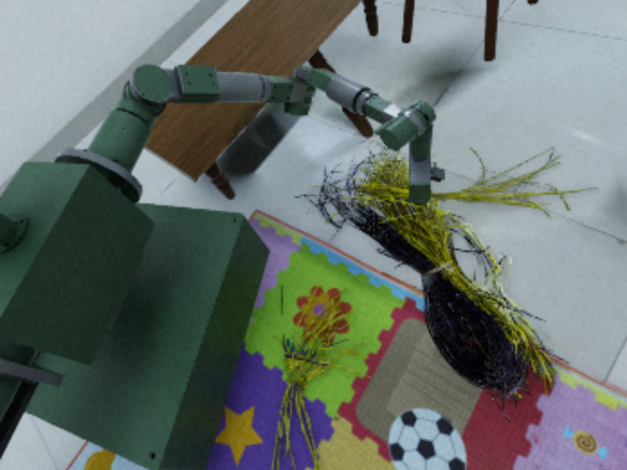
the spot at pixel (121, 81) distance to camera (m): 1.60
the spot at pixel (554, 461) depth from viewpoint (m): 0.85
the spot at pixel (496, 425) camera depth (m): 0.88
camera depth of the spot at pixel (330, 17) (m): 1.13
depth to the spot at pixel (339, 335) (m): 1.01
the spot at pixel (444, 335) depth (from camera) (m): 0.89
